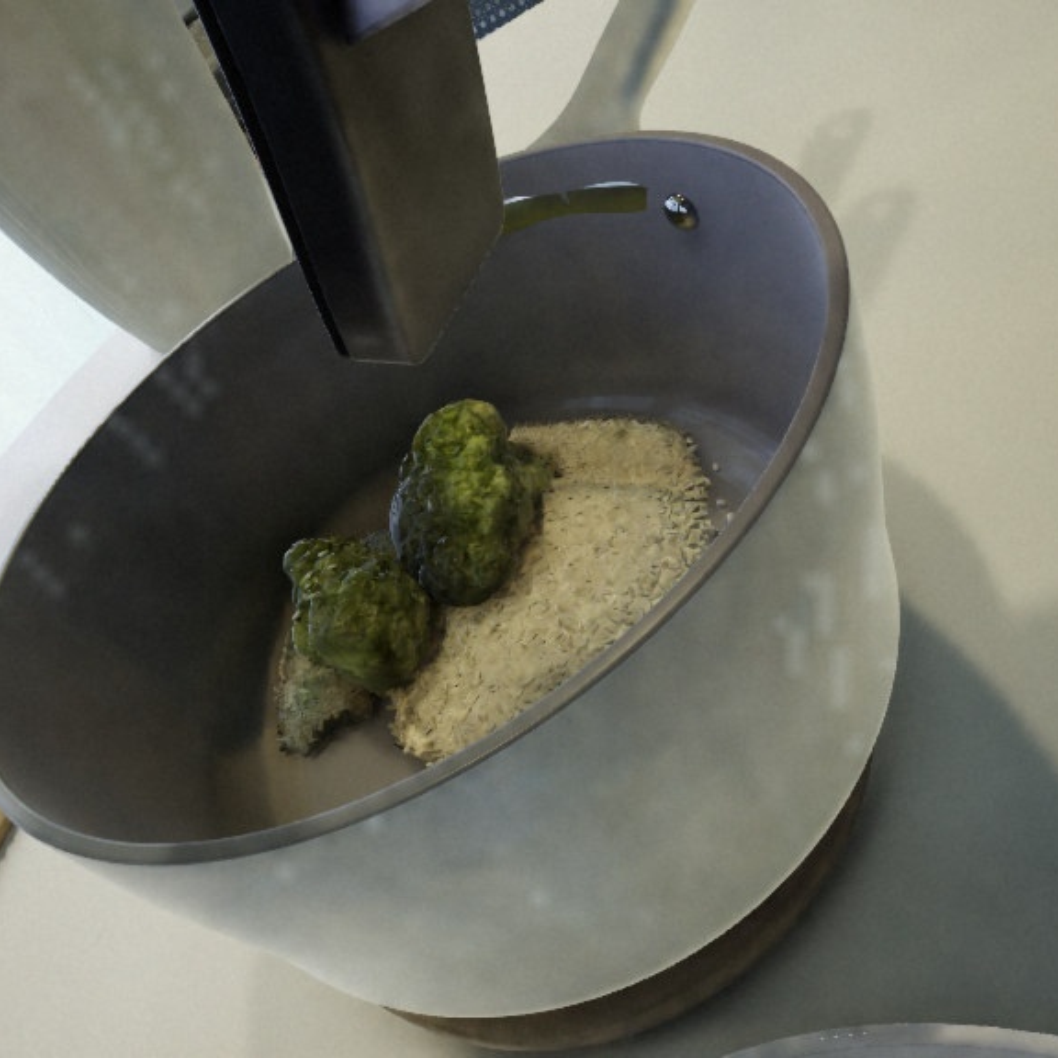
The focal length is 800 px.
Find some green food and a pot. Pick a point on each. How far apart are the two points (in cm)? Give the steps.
Green food: pixel (449, 491), depth ≈ 24.4 cm
Pot: pixel (403, 858), depth ≈ 10.6 cm
Difference across the image ≈ 5.5 cm
Depth difference = 24.4 − 10.6 = 13.8 cm
Total distance = √(difference across the image² + depth difference²) = √(5.5² + 13.8²) = 14.9 cm
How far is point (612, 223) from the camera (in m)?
0.219
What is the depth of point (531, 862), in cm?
11.2
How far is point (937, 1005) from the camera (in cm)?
15.7
